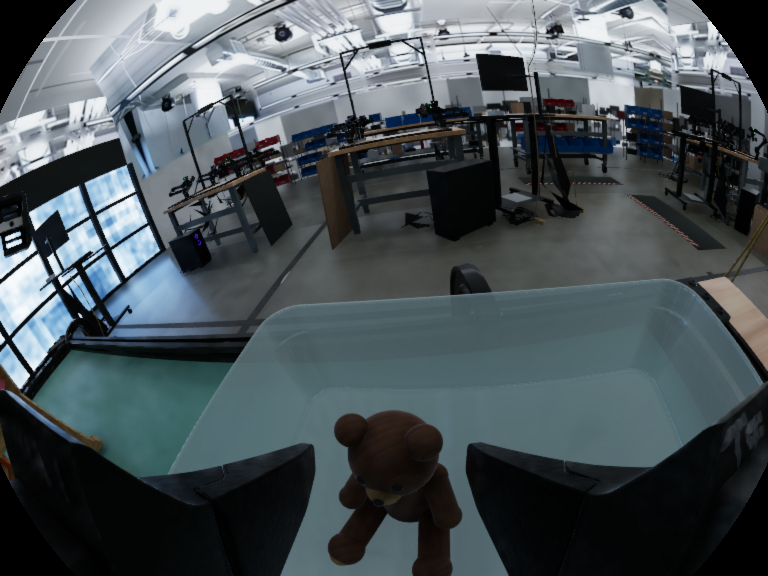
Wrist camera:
From fingertips to the surface at (131,432), what's the distance (millimeters)? -> 261 mm
Along the gripper frame's vertical axis, how far is the surface at (418,503) from where the gripper points (millimeters)? -> 30 mm down
What move in the plane normal to the approach direction makes the tool tip face the surface at (410,505) head-on (millimeters)? -> 8 mm right, 31 mm down
In gripper-forward terms, how far away is the surface at (410,505) from the tips (millimeters)? -> 21 mm
What side-to-side motion aligns the claw with the surface at (418,503) (millimeters)? -> 11 mm right
Advance the TCP 10 mm along its approach direction: would it remain short of the surface at (418,503)? -> yes
